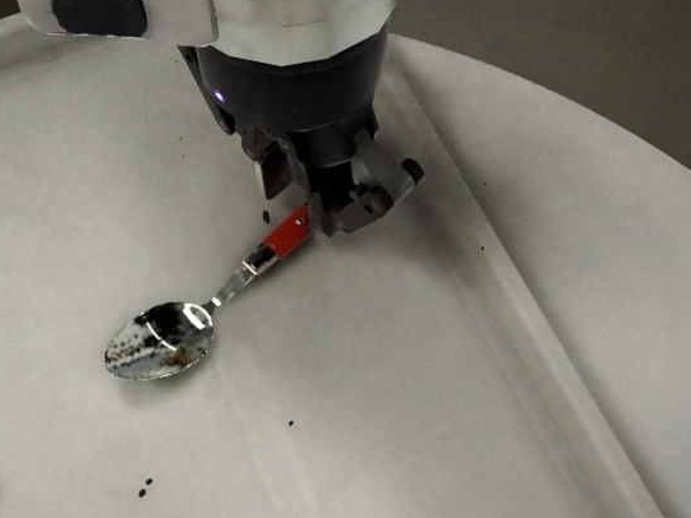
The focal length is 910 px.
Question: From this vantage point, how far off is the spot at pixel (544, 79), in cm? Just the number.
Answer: 143.6

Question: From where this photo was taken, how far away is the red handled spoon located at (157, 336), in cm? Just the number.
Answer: 46.3

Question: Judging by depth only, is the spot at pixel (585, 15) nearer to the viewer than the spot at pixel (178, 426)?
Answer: No.

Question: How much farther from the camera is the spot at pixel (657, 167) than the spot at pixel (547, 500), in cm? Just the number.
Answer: 8.6

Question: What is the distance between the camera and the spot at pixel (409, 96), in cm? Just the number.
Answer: 50.7

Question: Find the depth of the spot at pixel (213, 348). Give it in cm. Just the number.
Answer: 46.6

